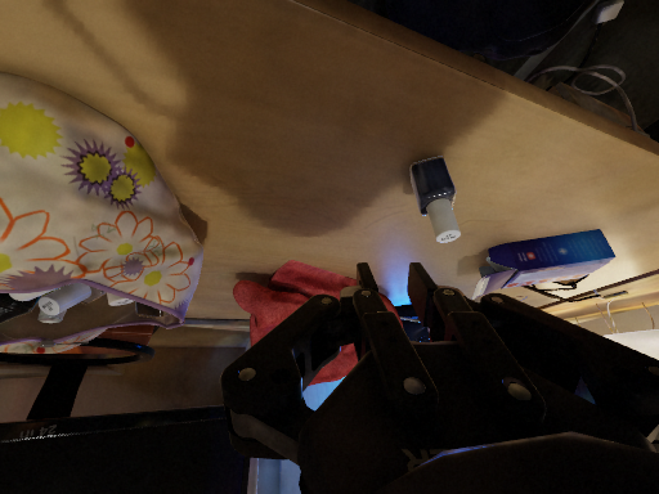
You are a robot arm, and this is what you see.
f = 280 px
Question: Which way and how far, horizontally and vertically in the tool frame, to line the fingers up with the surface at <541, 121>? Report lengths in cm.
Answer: The alignment correction needed for the surface at <541, 121> in the gripper frame is 11.0 centimetres to the right and 9.4 centimetres up.

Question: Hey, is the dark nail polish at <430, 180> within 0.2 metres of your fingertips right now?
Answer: yes

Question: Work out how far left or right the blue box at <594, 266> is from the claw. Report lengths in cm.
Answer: From here, 27.7 centimetres to the right.

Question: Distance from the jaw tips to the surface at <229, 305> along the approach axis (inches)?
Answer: 10.6 inches in the pointing direction.

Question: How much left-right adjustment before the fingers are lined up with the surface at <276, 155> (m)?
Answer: Roughly 0.077 metres to the left for the surface at <276, 155>.

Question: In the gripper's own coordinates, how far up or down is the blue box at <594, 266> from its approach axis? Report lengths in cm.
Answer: The gripper's vertical error to the blue box at <594, 266>, expressed in its own frame, is 5.7 centimetres down.

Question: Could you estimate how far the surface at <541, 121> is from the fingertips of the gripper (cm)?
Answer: roughly 15.5 centimetres

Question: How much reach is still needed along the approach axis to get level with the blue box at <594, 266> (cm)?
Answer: 15.3 centimetres or so.

